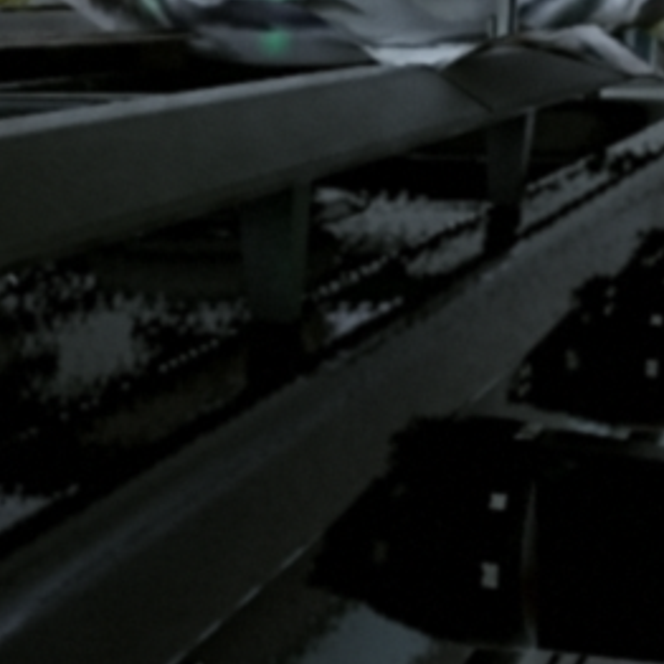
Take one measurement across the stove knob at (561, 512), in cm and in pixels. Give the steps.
Physical span ≈ 4.9 cm
Edges: (550, 653), (569, 430)
Span in pixels = √((569 - 550)² + (653 - 430)²) = 224 px
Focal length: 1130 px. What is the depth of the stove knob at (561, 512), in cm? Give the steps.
Distance = focal length · physical span / span in pixels = 1130 · 4.9 / 224 = 24.7 cm
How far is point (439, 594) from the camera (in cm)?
23.9
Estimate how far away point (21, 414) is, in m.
0.23
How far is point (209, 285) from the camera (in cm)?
33.6
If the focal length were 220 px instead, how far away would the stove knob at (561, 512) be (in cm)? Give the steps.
Distance = focal length · physical span / span in pixels = 220 · 4.9 / 224 = 4.8 cm
